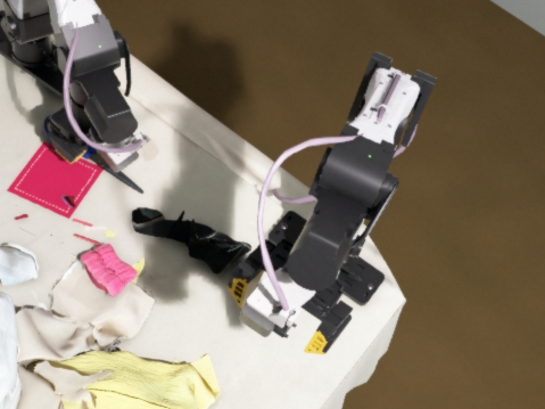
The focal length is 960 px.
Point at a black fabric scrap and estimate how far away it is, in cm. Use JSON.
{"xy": [211, 243], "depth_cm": 152.2}
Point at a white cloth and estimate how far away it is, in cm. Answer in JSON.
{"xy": [11, 266], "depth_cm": 143.4}
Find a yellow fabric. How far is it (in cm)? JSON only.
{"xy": [153, 406], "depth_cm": 133.3}
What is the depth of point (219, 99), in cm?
262.8
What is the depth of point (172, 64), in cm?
264.8
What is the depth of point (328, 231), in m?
1.04
